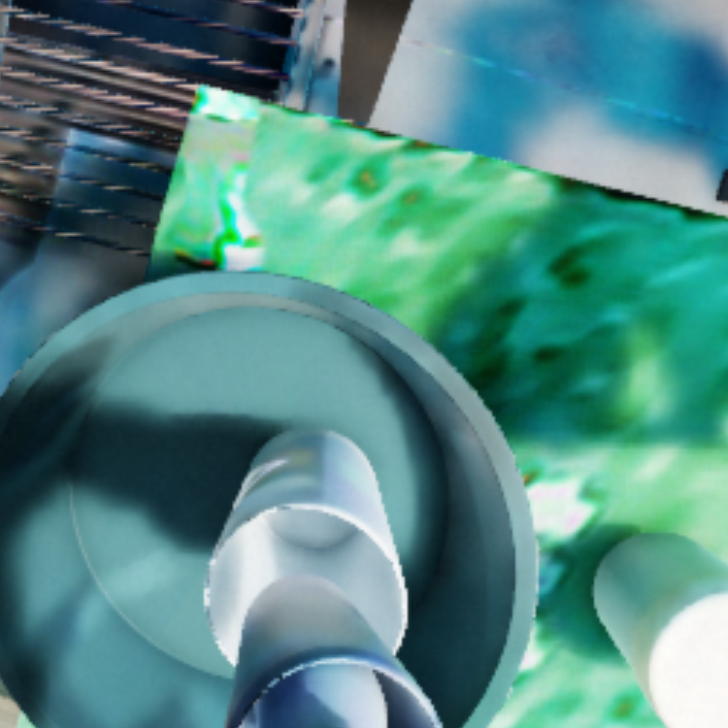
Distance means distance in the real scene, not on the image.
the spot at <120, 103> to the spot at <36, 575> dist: 78 cm
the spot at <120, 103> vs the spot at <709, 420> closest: the spot at <709, 420>
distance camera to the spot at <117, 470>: 33 cm
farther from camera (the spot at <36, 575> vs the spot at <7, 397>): the spot at <36, 575>
